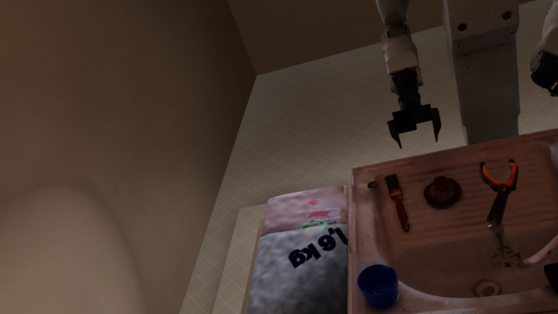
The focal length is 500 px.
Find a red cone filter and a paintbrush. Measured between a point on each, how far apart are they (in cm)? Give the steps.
Red cone filter: pixel (444, 189), depth ≈ 146.2 cm
Paintbrush: pixel (396, 195), depth ≈ 156.4 cm
Offset across the image ≈ 11.6 cm
Depth offset = 156.4 − 146.2 = 10.2 cm
Straight-line distance = √(offset across the image² + depth offset²) = √(11.6² + 10.2²) = 15.4 cm
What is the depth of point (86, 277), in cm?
203.3
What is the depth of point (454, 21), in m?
1.449
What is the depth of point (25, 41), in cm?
196.2
